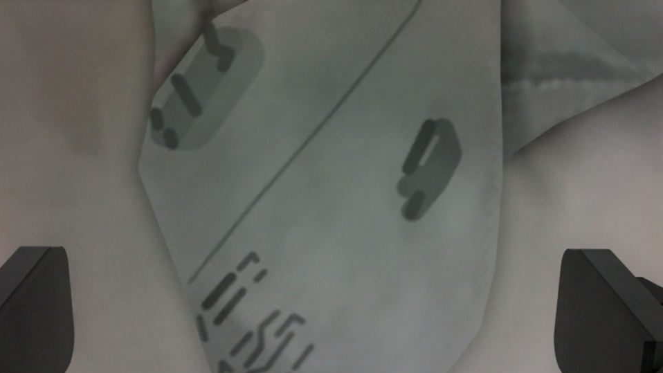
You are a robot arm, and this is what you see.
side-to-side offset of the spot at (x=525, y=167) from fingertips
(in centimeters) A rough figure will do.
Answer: 5 centimeters right.
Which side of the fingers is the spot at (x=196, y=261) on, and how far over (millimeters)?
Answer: 24 millimeters left.
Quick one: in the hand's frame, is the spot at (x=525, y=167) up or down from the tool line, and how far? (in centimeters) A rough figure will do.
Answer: 1 centimeter up.
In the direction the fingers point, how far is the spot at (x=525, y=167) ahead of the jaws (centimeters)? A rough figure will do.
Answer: 4 centimeters.
